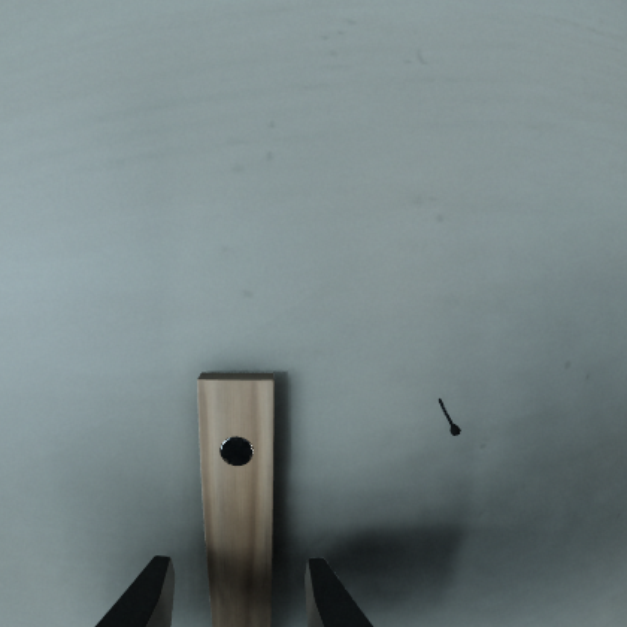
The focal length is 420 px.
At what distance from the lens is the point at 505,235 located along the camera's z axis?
0.10 meters

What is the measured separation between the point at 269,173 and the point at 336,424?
0.06m

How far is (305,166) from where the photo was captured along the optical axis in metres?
0.10

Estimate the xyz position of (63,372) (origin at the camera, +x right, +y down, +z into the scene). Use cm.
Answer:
(-6.4, 1.7, 9.4)

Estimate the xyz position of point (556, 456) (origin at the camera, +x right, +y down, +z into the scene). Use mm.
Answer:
(79, 46, 114)

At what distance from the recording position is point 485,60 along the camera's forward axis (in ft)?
0.32

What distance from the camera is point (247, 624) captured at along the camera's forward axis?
0.10 m

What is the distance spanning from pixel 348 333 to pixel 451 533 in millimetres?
73

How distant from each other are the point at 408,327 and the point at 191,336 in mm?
53

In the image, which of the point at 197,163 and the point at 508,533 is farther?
the point at 508,533

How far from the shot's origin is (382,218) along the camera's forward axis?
10.0 centimetres

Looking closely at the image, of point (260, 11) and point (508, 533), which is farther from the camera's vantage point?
point (508, 533)

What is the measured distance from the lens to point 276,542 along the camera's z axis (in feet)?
0.35

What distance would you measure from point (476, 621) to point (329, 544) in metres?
0.08

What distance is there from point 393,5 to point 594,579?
0.23 metres

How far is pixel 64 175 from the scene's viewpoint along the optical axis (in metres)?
0.09

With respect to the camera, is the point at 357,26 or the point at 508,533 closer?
the point at 357,26

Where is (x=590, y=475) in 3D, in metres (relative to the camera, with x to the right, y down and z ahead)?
(0.098, 0.058, 0.118)

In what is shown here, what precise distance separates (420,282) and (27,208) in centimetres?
10.4

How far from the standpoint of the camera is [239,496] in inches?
3.77

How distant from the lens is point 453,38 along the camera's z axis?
0.10m
